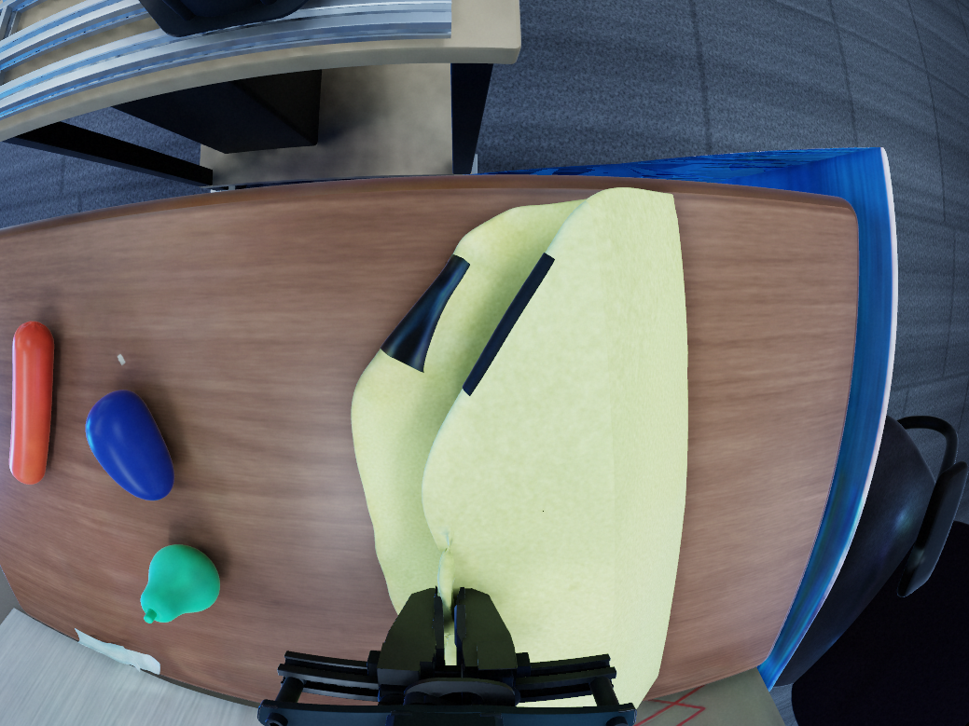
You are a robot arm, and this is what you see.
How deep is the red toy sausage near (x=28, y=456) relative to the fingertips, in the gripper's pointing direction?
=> 3.1 centimeters
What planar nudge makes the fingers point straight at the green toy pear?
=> left 14.2 centimeters, down 2.7 centimeters
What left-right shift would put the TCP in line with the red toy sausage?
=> left 25.1 centimeters
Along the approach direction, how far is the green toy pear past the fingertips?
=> 2.5 centimeters
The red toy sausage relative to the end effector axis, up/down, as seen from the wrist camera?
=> up 2.3 centimeters
